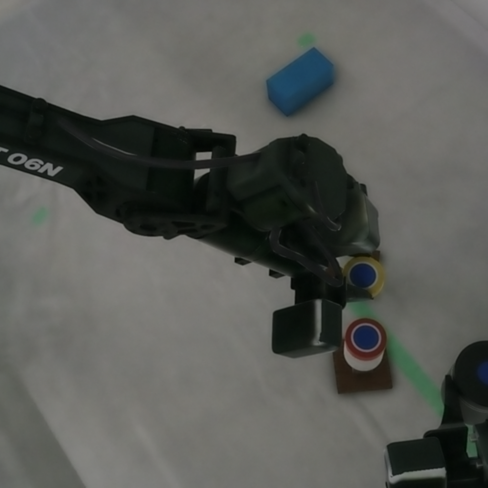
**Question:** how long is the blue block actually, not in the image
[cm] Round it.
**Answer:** 9 cm.

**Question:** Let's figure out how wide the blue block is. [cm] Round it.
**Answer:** 6 cm.

